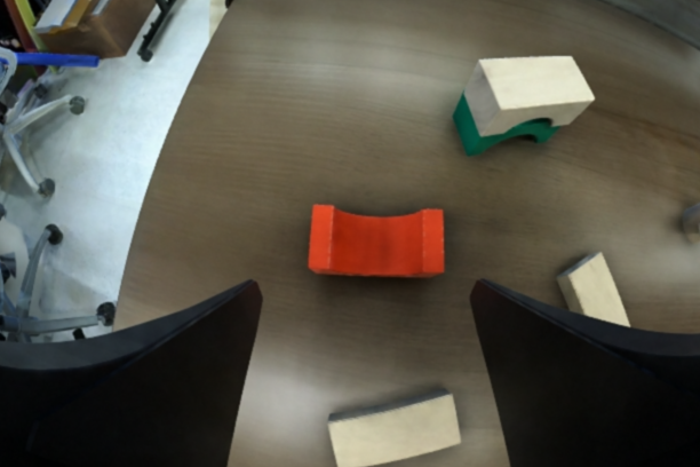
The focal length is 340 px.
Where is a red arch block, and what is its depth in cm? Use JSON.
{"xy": [376, 238], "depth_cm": 16.7}
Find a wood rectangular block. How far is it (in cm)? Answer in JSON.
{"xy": [415, 432], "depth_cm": 12.8}
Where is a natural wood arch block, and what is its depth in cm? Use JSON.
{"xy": [534, 79], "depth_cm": 14.5}
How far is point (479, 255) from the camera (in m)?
0.174
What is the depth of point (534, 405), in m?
0.062
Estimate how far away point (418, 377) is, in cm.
15.2
